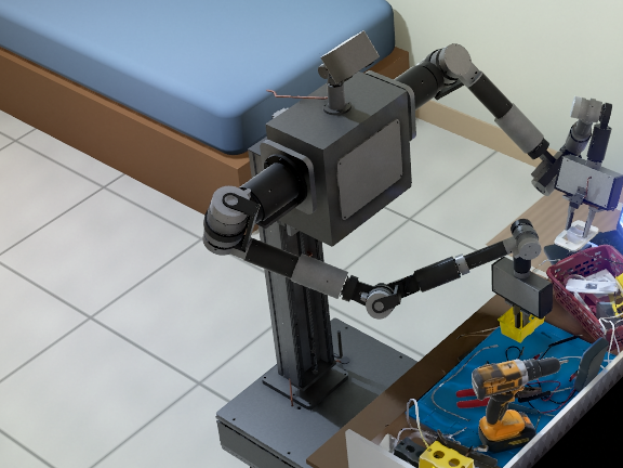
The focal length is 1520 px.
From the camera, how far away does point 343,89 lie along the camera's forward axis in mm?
3506

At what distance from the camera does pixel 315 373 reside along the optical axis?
422.2 centimetres

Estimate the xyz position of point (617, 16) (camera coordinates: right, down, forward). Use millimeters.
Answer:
(1008, -715, 4983)

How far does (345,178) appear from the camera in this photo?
3514 millimetres

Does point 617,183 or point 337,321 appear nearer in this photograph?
point 617,183

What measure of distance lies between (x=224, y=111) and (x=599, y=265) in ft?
5.95

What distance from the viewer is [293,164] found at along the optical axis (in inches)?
135.58

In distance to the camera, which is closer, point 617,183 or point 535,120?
point 617,183

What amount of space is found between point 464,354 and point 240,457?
838mm

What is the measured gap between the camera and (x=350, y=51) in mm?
3380

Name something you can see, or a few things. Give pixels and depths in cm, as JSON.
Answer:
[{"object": "white cover plate", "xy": [578, 285], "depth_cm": 365.3}]

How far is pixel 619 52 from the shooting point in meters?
5.06

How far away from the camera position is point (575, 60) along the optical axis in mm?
5208

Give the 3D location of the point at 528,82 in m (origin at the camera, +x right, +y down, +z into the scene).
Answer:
(0.778, -0.541, 5.423)

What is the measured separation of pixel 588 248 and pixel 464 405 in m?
0.57

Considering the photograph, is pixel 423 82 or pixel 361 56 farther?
pixel 423 82

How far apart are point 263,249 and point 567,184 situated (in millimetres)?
756

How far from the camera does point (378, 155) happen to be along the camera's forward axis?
11.741 ft
